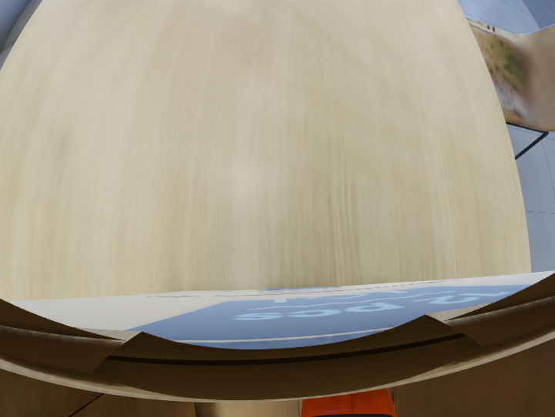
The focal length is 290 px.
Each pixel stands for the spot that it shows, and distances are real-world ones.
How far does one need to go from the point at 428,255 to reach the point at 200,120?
0.965 feet

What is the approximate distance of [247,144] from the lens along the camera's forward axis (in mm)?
312

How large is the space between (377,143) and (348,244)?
0.396 ft

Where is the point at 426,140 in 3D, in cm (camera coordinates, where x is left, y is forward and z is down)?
(-17.6, 31.5, -8.6)

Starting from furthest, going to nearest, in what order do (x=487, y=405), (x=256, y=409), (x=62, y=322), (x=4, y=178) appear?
(x=4, y=178) → (x=256, y=409) → (x=487, y=405) → (x=62, y=322)

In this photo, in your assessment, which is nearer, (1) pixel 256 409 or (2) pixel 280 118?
(1) pixel 256 409

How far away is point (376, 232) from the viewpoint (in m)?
0.288

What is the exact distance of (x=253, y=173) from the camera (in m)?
0.303

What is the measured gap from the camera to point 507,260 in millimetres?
278

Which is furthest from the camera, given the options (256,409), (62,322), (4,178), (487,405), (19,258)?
(4,178)

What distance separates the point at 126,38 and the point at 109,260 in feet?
1.070

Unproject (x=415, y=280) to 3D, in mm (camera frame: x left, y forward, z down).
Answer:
(-143, 275, 74)

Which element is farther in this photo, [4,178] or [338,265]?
[4,178]

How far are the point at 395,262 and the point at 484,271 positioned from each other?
121 millimetres

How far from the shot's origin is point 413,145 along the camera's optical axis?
31.3 cm

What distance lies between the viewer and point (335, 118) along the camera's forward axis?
320mm

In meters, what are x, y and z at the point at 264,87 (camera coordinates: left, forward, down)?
(0.019, 0.331, -0.144)

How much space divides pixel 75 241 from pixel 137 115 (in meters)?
0.164

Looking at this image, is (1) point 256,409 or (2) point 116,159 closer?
(1) point 256,409

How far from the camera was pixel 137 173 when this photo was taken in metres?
0.305

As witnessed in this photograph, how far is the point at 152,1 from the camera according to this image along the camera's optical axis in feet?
1.262

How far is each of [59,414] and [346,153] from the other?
0.318 m

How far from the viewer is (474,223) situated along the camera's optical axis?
290mm
